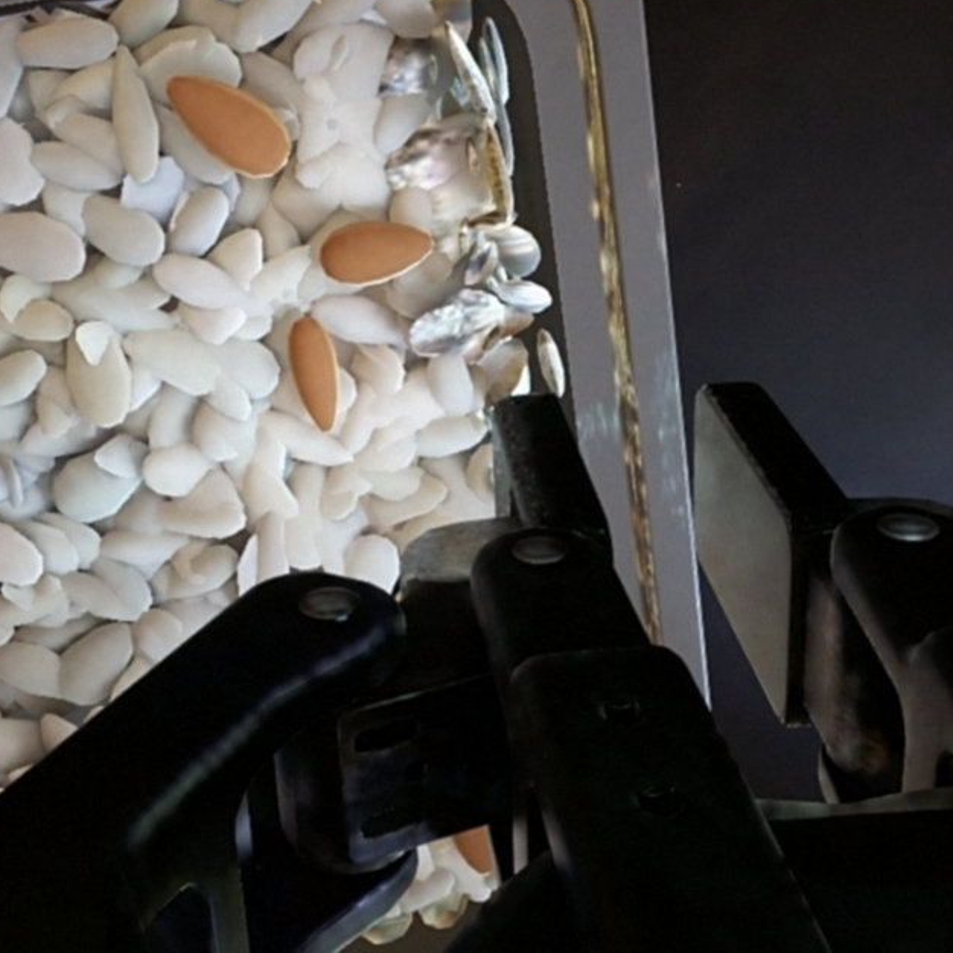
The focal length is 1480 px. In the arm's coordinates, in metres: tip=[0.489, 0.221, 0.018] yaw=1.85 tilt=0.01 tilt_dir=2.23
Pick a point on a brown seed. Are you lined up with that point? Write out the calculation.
Brown seed: at (312, 370)
Where the gripper would land: (574, 356)
Error right in the picture ≈ -0.035 m
Error up in the picture ≈ 0.000 m
Picture right, in the arm's axes = (cos(yaw), sin(yaw)) = (cos(1.85), sin(1.85)) = (-0.276, 0.961)
Picture up, in the arm's axes = (-sin(yaw), cos(yaw)) = (-0.961, -0.276)
Move = error right × picture right + error up × picture up = -0.035 × (-0.276, 0.961) + 0.000 × (-0.961, -0.276) = (0.010, -0.034) m
Goal = tip + move = (0.489, 0.221) + (0.010, -0.034) = (0.499, 0.187) m
Length of the move = √(0.010² + (-0.034)²) = 0.035 m
Lined up (within 0.02 m)? 0.035 ≥ 0.02, so no
